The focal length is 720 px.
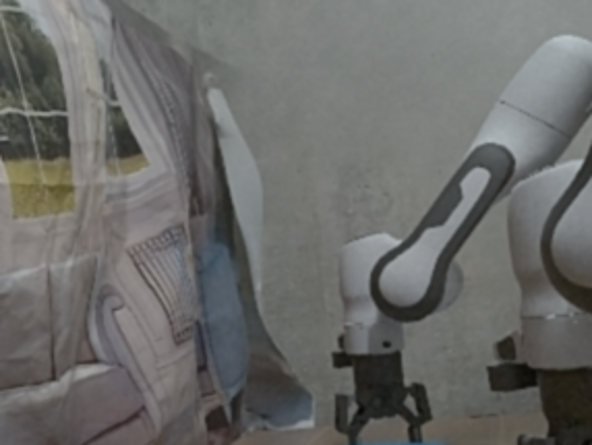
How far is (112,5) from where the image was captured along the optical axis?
5.739 feet

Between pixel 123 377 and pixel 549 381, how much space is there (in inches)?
24.82

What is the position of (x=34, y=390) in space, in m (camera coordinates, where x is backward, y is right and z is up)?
(-0.860, -0.331, -0.211)

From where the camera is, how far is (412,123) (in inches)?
60.70

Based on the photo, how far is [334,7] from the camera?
1603 millimetres

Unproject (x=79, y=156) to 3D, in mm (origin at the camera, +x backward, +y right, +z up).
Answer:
(-969, -296, 90)

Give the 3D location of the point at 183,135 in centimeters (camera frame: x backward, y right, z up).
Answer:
(-143.9, -22.7, 17.0)

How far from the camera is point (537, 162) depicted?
0.99 meters

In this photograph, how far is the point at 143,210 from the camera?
1.25 meters

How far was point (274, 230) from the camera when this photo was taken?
1604mm

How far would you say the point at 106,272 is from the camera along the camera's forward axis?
1124 mm

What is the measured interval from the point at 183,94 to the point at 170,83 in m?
0.04

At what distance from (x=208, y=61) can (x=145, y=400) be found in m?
0.88

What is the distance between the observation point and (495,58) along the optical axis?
4.950ft

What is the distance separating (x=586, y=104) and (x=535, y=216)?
1.269 ft

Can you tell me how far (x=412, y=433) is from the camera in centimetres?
111.2
